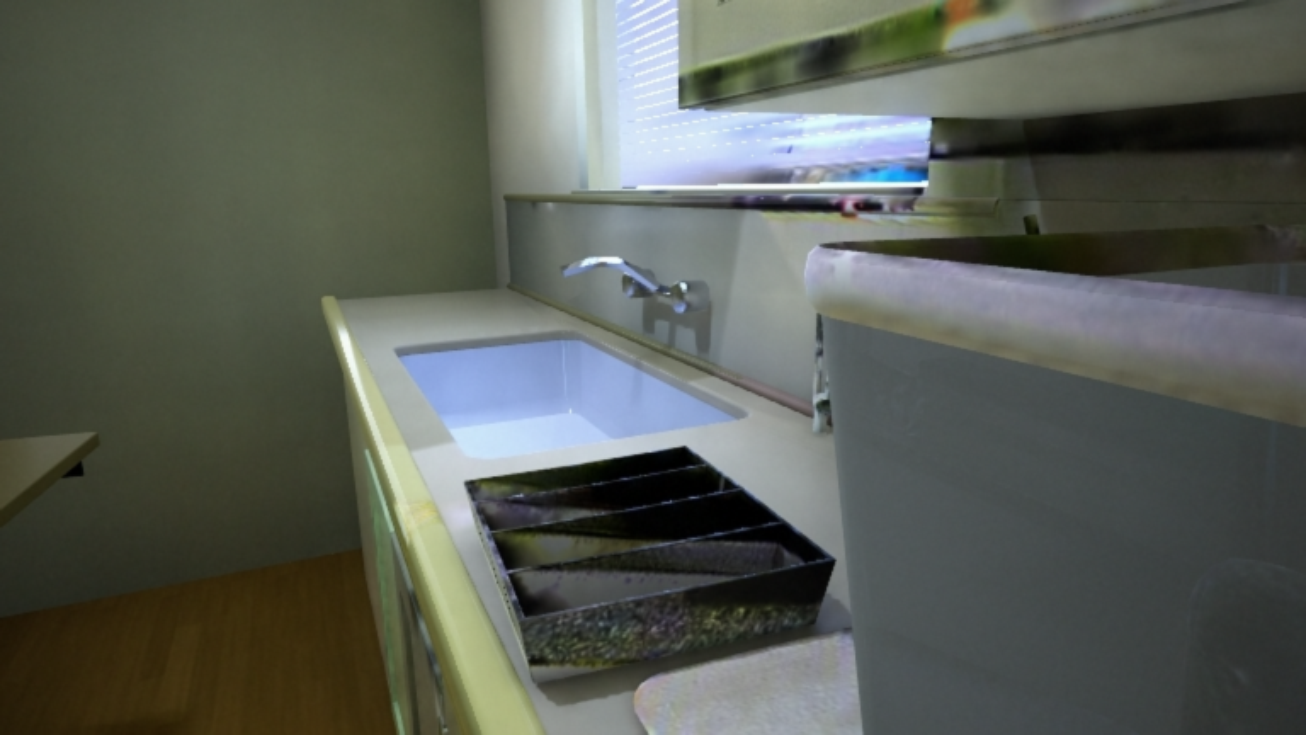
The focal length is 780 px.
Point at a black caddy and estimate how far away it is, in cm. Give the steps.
Pixel: (679, 572)
Edge pixels: (495, 583), (787, 521)
Span in pixels = sqrt((787 - 495)**2 + (583 - 521)**2) = 299 px
Physical span ~ 21.8 cm
Depth = focal length * physical span / span in pixels = 780 * 21.8 / 299 = 56.9 cm
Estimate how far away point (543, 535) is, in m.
0.592
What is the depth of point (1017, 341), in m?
0.169
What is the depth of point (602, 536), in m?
0.609
